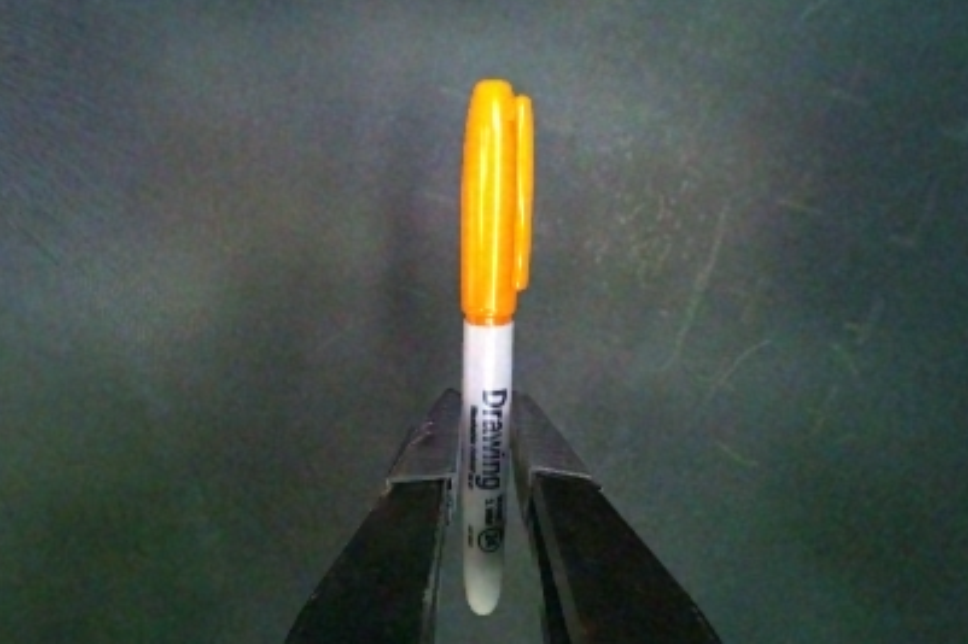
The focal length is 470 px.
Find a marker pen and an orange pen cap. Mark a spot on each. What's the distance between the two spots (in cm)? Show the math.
Marker pen: at (476, 473), depth ≈ 11.7 cm
Orange pen cap: at (500, 141), depth ≈ 9.6 cm
Gap in the image plane ≈ 7.6 cm
Depth gap = 11.7 - 9.6 = 2.1 cm
Total distance = √(gap in the image plane² + depth gap²) = √(7.6² + 2.1²) = 7.9 cm
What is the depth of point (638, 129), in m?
0.18
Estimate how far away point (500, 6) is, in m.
0.17
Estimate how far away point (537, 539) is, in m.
0.10
